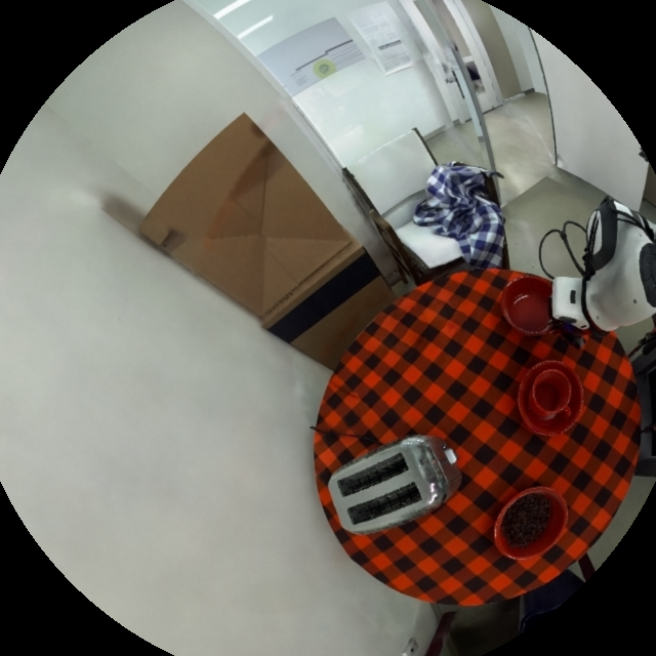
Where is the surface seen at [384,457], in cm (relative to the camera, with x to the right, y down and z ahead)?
(9.9, 22.6, 38.8)

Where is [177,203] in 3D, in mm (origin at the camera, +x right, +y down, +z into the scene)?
(-488, -405, 639)

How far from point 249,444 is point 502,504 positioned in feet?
2.137

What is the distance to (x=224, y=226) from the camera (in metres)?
0.762

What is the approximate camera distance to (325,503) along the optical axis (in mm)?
570

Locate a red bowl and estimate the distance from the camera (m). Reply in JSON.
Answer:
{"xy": [499, 539], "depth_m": 0.285}

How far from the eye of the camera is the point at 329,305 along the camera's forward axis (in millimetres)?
1117

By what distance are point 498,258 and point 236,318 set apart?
1121 mm

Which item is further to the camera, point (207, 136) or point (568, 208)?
point (568, 208)

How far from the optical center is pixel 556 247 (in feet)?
3.630

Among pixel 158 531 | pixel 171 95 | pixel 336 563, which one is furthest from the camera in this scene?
pixel 171 95

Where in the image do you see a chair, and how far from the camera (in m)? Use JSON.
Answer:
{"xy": [379, 179], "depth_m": 1.075}

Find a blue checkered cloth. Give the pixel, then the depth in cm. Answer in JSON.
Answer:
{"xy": [457, 185], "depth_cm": 92.5}

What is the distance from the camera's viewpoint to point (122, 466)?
288mm

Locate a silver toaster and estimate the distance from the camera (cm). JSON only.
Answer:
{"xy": [418, 474], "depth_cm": 34.2}

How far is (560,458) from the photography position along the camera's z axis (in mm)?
316

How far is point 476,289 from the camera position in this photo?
24.42 inches

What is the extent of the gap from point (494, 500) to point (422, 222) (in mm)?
1165

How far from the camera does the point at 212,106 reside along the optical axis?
67.0cm

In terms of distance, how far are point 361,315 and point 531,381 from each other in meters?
0.873

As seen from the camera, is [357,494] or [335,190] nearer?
[357,494]
